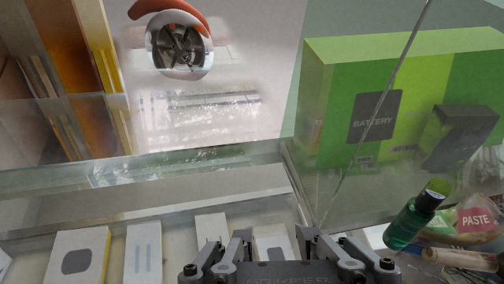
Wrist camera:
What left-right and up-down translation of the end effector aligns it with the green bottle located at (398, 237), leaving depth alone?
right by 0.177 m, down by 0.063 m

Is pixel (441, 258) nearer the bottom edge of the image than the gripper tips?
yes

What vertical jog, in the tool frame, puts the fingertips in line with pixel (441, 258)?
down by 0.077 m

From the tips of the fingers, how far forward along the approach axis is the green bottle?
about 0.159 m

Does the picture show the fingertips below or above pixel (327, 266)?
above

